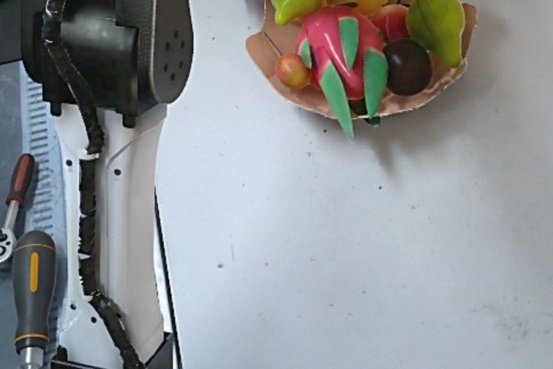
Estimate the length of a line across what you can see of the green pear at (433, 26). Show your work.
Real size ≈ 6.1 cm
Edges: (406, 24), (463, 30)
Size in the image = √((463 - 406)² + (30 - 24)²) = 57 px
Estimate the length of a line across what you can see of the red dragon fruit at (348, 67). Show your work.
Real size ≈ 8.6 cm
Edges: (312, 86), (382, 51)
Size in the image = √((382 - 312)² + (86 - 51)²) = 78 px
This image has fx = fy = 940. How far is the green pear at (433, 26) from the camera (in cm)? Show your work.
Distance from the camera = focal length · real size / size in the image = 940 · 6.1 / 57 = 100.6 cm
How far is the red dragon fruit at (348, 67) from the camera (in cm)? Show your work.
Distance from the camera = focal length · real size / size in the image = 940 · 8.6 / 78 = 103.6 cm
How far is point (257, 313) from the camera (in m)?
0.866
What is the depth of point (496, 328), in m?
0.848
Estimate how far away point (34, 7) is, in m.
0.583
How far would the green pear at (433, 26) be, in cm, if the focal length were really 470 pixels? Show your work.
Distance from the camera = focal length · real size / size in the image = 470 · 6.1 / 57 = 50.3 cm
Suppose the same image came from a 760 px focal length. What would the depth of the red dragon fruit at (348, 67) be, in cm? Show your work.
Distance from the camera = focal length · real size / size in the image = 760 · 8.6 / 78 = 83.8 cm
